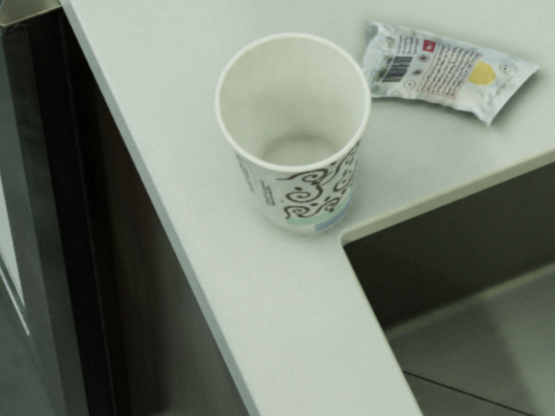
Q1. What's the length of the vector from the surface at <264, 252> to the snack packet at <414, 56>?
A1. 0.5 ft

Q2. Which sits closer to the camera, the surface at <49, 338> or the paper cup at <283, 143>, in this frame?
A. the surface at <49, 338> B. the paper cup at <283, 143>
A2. B

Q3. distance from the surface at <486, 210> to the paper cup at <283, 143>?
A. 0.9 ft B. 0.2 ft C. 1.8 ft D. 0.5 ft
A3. D

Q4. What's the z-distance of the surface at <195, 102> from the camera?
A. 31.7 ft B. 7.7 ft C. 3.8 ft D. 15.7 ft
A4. B

